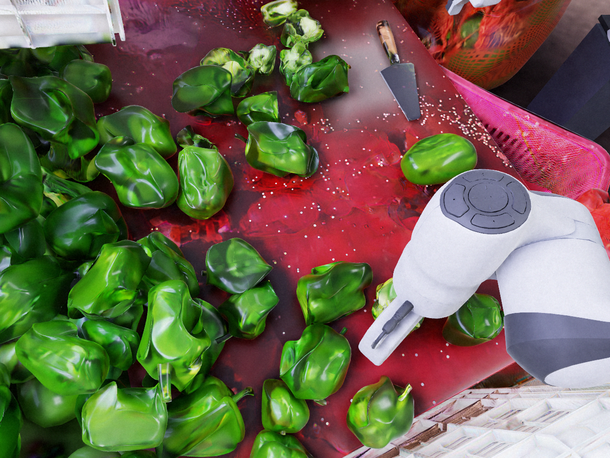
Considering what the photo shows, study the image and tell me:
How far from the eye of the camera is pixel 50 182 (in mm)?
580

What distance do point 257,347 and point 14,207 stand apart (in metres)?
0.340

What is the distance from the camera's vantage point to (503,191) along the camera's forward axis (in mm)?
339

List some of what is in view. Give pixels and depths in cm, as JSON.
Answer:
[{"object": "square green pepper", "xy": [118, 409], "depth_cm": 41.1}, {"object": "cut pepper", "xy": [291, 33], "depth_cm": 79.3}]

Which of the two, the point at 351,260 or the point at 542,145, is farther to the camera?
the point at 542,145

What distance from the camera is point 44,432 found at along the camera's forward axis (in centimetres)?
47.9

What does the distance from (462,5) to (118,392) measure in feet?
2.169

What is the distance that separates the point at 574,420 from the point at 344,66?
619 mm

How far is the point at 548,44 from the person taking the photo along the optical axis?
4.304ft

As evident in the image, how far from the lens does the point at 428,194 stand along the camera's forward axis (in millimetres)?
689

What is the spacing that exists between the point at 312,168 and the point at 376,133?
0.161 metres

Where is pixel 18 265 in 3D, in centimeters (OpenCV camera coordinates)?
(-33.8, 4.3, 47.1)

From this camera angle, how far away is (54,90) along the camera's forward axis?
538mm

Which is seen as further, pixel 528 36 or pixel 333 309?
pixel 528 36

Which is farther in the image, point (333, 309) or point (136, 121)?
point (136, 121)

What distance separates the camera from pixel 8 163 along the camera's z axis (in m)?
0.491

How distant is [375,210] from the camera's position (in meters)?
0.667

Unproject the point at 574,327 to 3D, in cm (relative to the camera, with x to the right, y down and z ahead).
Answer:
(21.2, 7.7, 31.4)
